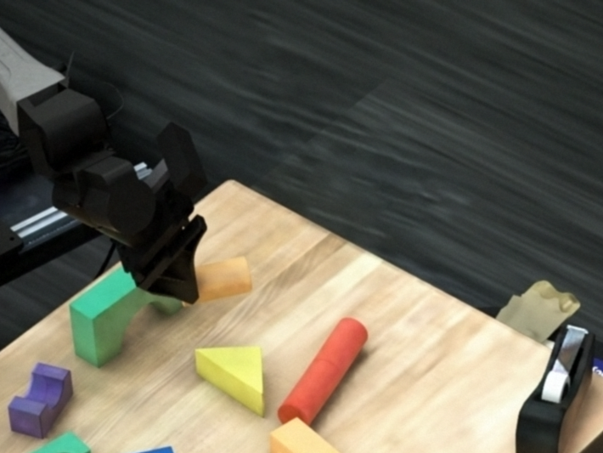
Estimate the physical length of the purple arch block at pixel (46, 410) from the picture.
Roughly 0.09 m
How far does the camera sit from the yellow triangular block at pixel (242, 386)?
Roughly 3.01 m
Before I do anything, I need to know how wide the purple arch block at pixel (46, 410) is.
Roughly 0.04 m
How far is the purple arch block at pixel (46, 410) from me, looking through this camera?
Roughly 2.98 m
